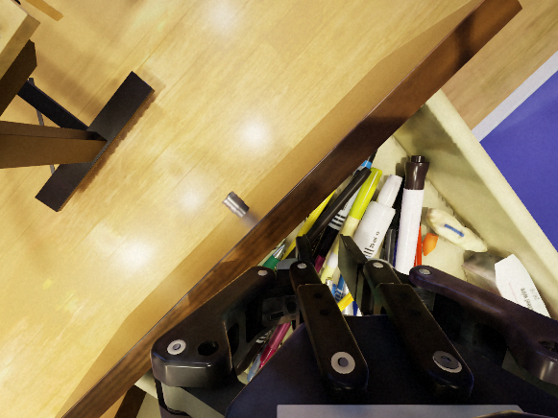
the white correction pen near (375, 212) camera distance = 23.9 cm
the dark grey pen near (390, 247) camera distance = 25.2 cm
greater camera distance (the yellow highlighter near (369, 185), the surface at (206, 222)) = The surface at (206, 222)
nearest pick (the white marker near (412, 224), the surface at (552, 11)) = The white marker near (412, 224)
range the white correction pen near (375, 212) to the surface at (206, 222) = 108.3 cm
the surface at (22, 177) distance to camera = 110.1 cm
